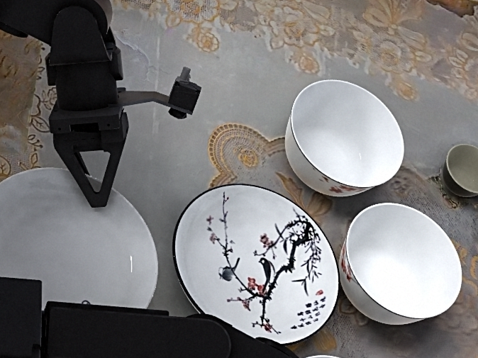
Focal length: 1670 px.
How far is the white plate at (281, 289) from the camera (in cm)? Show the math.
Physical size ~ 18.1 cm
Edge pixels: (175, 224), (338, 298)
Size in pixels = sqrt((338 - 175)**2 + (298 - 224)**2) = 179 px
Distance from the camera = focal length * physical size / size in pixels = 1670 * 18.1 / 179 = 168.9 cm
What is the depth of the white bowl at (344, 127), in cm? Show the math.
Physical size ~ 13.2 cm
Edge pixels: (287, 125), (403, 154)
Size in pixels = sqrt((403 - 287)**2 + (154 - 125)**2) = 120 px
Distance from the camera = focal length * physical size / size in pixels = 1670 * 13.2 / 120 = 183.7 cm
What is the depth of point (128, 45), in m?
1.786
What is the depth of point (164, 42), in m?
1.806
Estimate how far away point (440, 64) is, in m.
1.931
